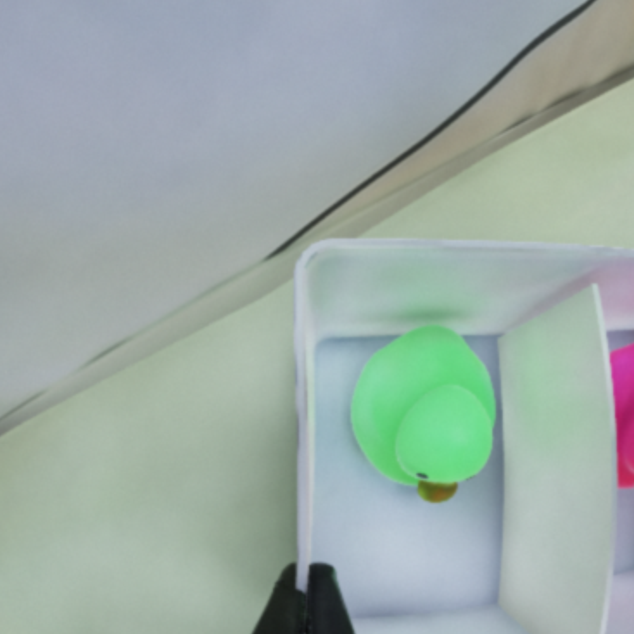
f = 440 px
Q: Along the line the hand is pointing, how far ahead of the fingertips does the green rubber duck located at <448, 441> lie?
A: approx. 2.4 cm
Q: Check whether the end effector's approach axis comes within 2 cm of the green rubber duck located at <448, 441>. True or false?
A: false
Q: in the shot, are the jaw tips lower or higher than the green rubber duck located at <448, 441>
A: lower
